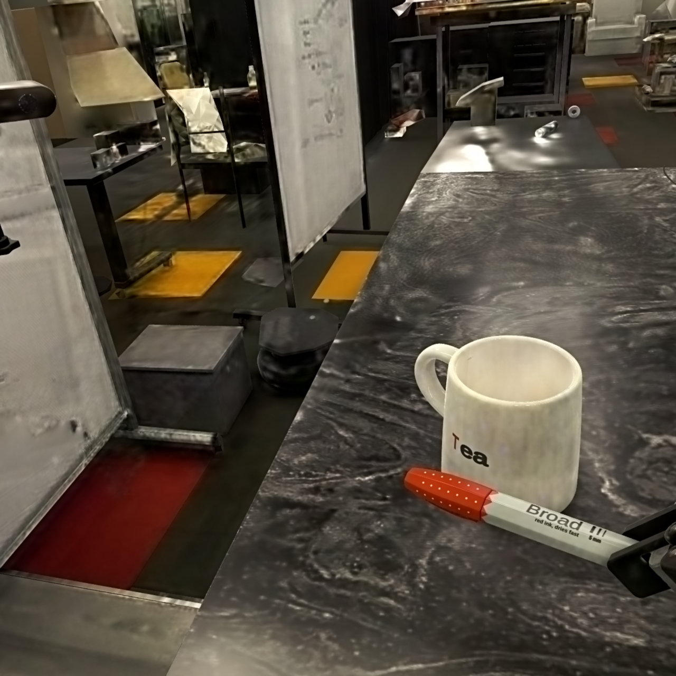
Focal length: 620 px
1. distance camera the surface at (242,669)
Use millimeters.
365 millimetres
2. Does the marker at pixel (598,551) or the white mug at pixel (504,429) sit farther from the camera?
the white mug
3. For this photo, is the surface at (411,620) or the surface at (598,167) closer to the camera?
the surface at (411,620)
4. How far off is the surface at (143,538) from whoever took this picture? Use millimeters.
1757 millimetres
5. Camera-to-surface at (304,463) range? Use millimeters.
516 millimetres
